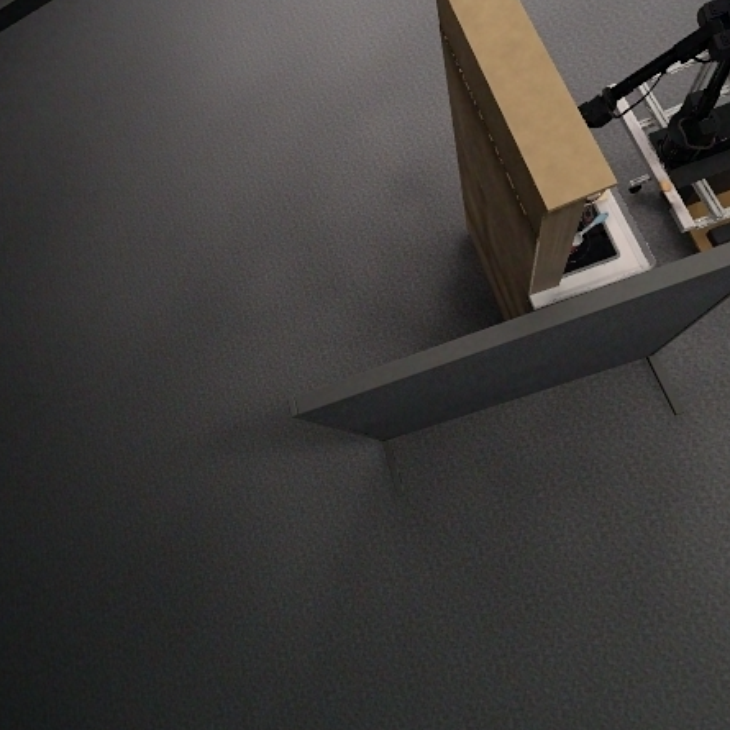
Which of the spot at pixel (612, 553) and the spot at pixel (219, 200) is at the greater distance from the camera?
The spot at pixel (219, 200).

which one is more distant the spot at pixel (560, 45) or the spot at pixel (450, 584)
The spot at pixel (560, 45).

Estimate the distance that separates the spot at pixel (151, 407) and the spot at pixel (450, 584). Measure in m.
Around 1.55 m.

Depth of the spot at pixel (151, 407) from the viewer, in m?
Around 2.19 m.

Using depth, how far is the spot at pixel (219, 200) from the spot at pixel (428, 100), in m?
Around 1.15 m.

